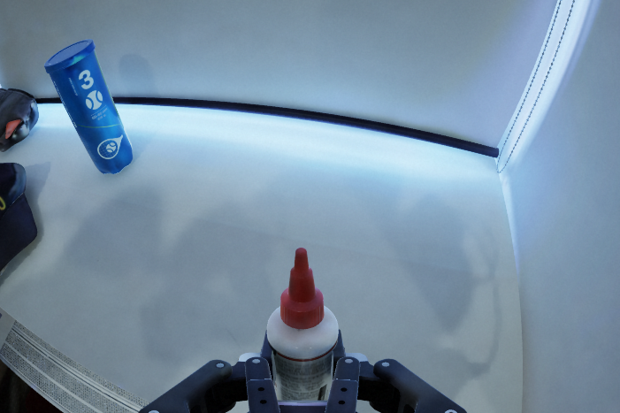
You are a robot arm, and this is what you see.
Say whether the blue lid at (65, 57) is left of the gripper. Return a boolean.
True
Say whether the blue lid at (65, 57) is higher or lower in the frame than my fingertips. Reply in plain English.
The blue lid at (65, 57) is higher in the frame.
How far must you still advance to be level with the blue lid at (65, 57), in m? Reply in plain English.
Looking down the gripper's axis, the fingertips are behind the blue lid at (65, 57) by 0.14 m.
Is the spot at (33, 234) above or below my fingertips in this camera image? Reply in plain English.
In the camera image, the spot at (33, 234) is above the fingertips.
